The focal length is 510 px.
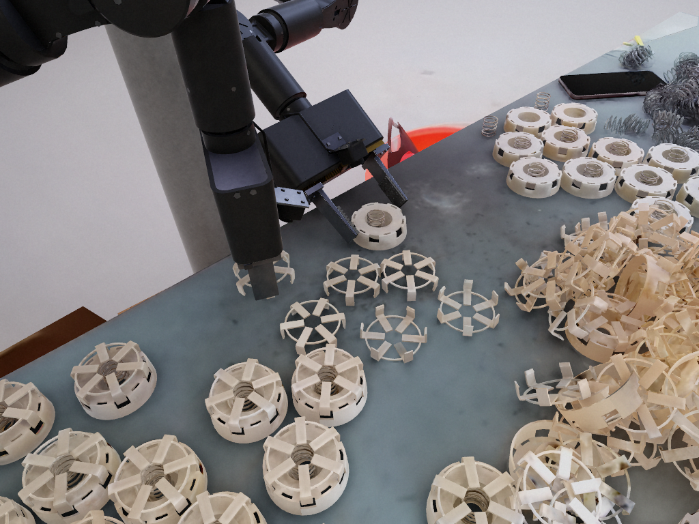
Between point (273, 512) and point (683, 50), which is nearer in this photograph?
point (273, 512)

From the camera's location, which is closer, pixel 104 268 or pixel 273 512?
pixel 273 512

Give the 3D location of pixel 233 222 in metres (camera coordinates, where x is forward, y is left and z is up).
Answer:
(0.387, 0.087, 0.030)

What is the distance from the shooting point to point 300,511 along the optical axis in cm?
37.6

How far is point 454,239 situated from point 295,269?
0.19m

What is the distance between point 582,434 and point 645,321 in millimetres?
155

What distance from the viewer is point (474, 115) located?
85.09 inches

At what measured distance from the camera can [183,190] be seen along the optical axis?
3.011ft

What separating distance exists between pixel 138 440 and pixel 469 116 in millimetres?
2010

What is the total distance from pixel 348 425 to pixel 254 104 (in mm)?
2116

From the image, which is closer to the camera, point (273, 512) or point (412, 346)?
point (273, 512)

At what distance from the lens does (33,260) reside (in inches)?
63.59

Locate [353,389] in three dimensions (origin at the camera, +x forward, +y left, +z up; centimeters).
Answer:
(42.2, -0.4, -10.5)

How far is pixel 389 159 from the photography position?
154.6 centimetres

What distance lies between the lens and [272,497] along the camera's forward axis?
0.39m

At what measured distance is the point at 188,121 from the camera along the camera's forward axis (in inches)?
32.45

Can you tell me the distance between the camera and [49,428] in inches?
17.27

